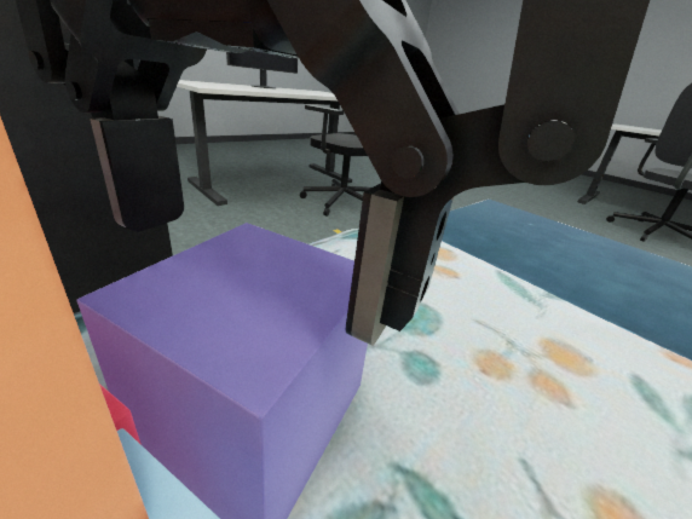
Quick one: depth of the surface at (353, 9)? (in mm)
About 38 mm.
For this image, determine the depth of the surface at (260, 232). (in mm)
About 142 mm.
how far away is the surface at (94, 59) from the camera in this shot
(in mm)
About 76 mm.
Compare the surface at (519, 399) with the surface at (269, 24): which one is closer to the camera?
The surface at (269, 24).
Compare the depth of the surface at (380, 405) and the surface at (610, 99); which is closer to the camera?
The surface at (610, 99).
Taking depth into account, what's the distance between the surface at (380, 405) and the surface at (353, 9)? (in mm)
About 154 mm.
